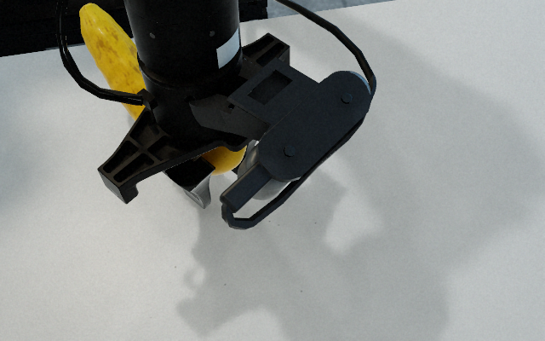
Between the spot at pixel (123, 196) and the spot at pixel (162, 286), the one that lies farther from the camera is the spot at pixel (162, 286).
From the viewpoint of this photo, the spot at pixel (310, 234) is 43.4 centimetres away.
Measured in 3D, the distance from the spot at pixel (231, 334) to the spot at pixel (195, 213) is 9.7 centimetres.
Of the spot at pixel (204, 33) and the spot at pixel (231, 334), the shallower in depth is the spot at pixel (204, 33).
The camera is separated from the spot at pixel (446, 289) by 40.9 centimetres.
